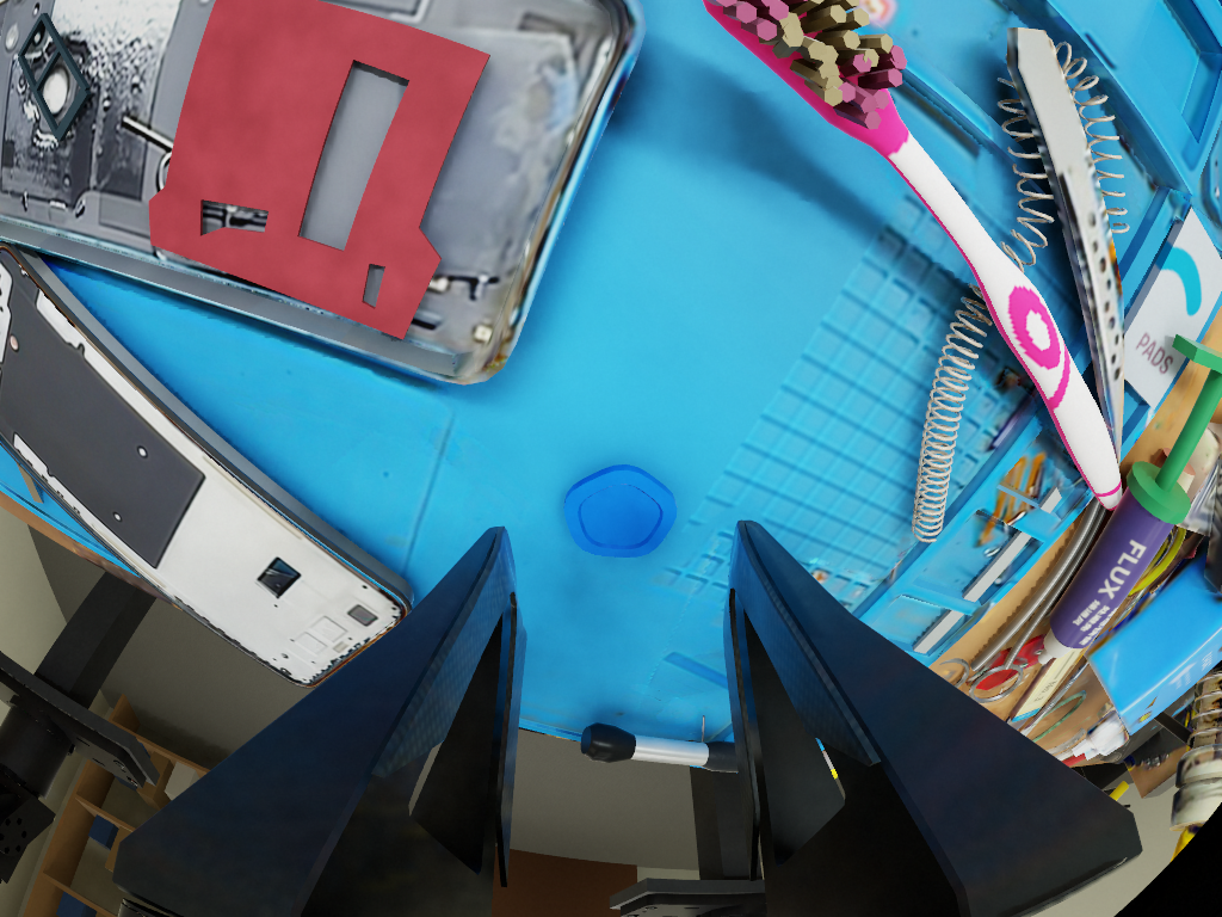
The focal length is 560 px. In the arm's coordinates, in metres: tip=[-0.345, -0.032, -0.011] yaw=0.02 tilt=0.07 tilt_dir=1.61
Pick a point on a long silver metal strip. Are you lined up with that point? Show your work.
Long silver metal strip: pixel (1104, 315)
Spot straight below the gripper: (616, 474)
Gap right in the picture ≈ 0.117 m
Gap up in the picture ≈ 0.044 m
Picture right, in the arm's axes = (cos(yaw), sin(yaw)) = (cos(0.02), sin(0.02)) = (1.000, 0.020)
Picture up, in the arm's axes = (-sin(yaw), cos(yaw)) = (-0.020, 1.000)
Move = gap right * picture right + gap up * picture up = 0.117 * (1.000, 0.020) + 0.044 * (-0.020, 1.000) = (0.116, 0.046) m
New position = tip + move = (-0.345, -0.032) + (0.116, 0.046) = (-0.229, 0.014) m
Distance to move = sqrt(0.116^2 + 0.046^2) = 0.125 m
Lined up (within 0.02 m)? 0.125 >= 0.02, so no
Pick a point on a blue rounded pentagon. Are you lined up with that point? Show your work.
Blue rounded pentagon: pixel (611, 506)
Spot straight below the gripper: (616, 474)
Gap right in the picture ≈ -0.001 m
Gap up in the picture ≈ -0.010 m
Picture right, in the arm's axes = (cos(yaw), sin(yaw)) = (cos(0.02), sin(0.02)) = (1.000, 0.020)
Picture up, in the arm's axes = (-sin(yaw), cos(yaw)) = (-0.020, 1.000)
Move = gap right * picture right + gap up * picture up = -0.001 * (1.000, 0.020) + (-0.010) * (-0.020, 1.000) = (-0.001, -0.010) m
New position = tip + move = (-0.345, -0.032) + (-0.001, -0.010) = (-0.346, -0.042) m
Distance to move = sqrt((-0.001)^2 + (-0.010)^2) = 0.010 m
Lined up (within 0.02 m)? 0.010 < 0.02, so yes
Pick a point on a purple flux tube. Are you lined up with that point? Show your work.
Purple flux tube: pixel (1081, 607)
Spot straight below the gripper: (616, 474)
Gap right in the picture ≈ 0.164 m
Gap up in the picture ≈ -0.057 m
Picture right, in the arm's axes = (cos(yaw), sin(yaw)) = (cos(0.02), sin(0.02)) = (1.000, 0.020)
Picture up, in the arm's axes = (-sin(yaw), cos(yaw)) = (-0.020, 1.000)
Move = gap right * picture right + gap up * picture up = 0.164 * (1.000, 0.020) + (-0.057) * (-0.020, 1.000) = (0.165, -0.054) m
New position = tip + move = (-0.345, -0.032) + (0.165, -0.054) = (-0.180, -0.086) m
Distance to move = sqrt(0.165^2 + (-0.054)^2) = 0.174 m
Lined up (within 0.02 m)? 0.174 >= 0.02, so no
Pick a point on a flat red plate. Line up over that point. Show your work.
Flat red plate: pixel (271, 99)
Spot straight below the gripper: (616, 474)
Gap right in the picture ≈ -0.059 m
Gap up in the picture ≈ 0.085 m
Picture right, in the arm's axes = (cos(yaw), sin(yaw)) = (cos(0.02), sin(0.02)) = (1.000, 0.020)
Picture up, in the arm's axes = (-sin(yaw), cos(yaw)) = (-0.020, 1.000)
Move = gap right * picture right + gap up * picture up = -0.059 * (1.000, 0.020) + 0.085 * (-0.020, 1.000) = (-0.061, 0.084) m
New position = tip + move = (-0.345, -0.032) + (-0.061, 0.084) = (-0.406, 0.052) m
Distance to move = sqrt((-0.061)^2 + 0.084^2) = 0.104 m
Lined up already (within 0.02 m)? 0.104 >= 0.02, so no
